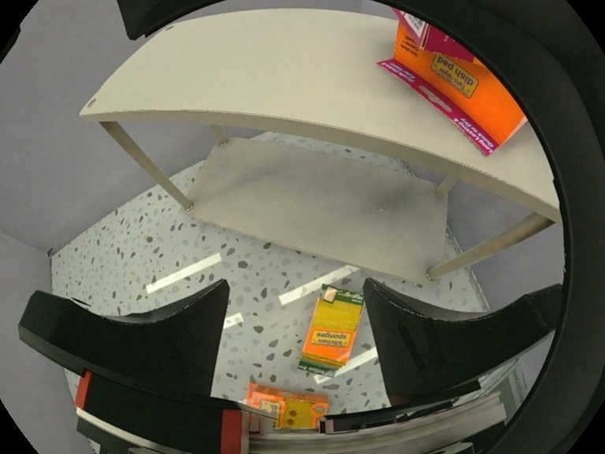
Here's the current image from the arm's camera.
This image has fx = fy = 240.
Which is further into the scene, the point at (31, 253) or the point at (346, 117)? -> point at (31, 253)
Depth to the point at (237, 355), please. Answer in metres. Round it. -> 0.39
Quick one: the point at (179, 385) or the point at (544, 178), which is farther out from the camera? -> point at (544, 178)
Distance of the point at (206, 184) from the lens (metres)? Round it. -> 0.45
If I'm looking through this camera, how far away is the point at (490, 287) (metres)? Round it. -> 0.40
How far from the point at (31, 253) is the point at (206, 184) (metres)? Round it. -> 0.77
